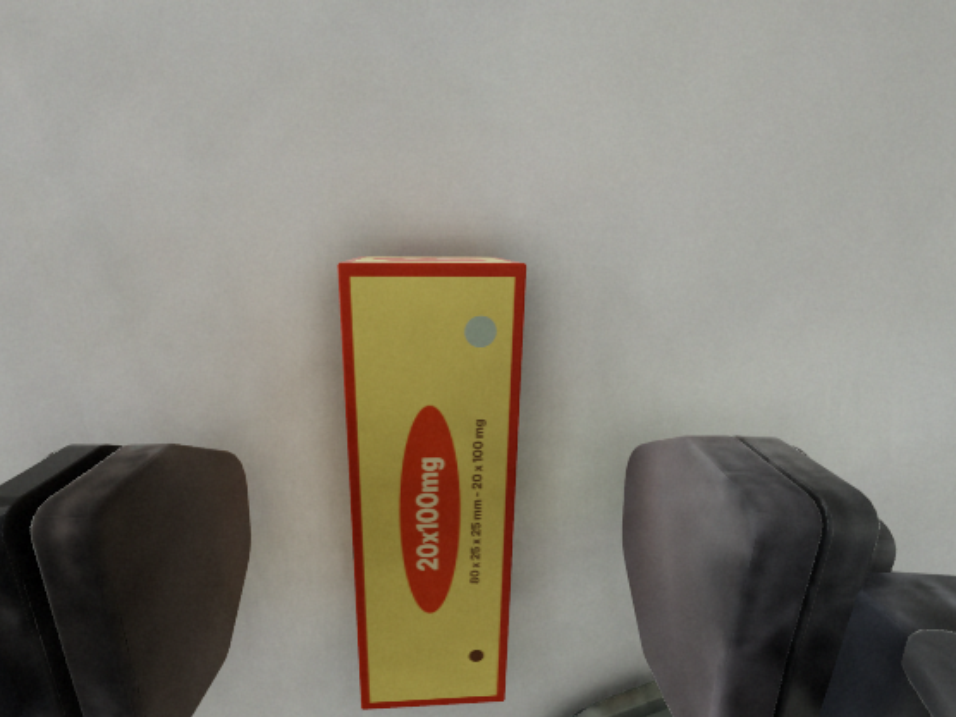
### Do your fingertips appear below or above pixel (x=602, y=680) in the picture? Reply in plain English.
In the picture, the fingertips are above pixel (x=602, y=680).

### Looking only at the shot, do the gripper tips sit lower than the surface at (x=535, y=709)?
No.

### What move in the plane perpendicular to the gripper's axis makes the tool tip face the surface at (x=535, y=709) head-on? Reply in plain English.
Roughly 2.5 cm right and 7.7 cm down.

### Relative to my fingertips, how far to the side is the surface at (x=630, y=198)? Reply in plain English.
3.7 cm right or so.

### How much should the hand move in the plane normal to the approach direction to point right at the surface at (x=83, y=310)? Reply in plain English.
Shift 6.8 cm left and 3.0 cm up.

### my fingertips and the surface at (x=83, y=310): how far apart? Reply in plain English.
The gap is 7.6 cm.

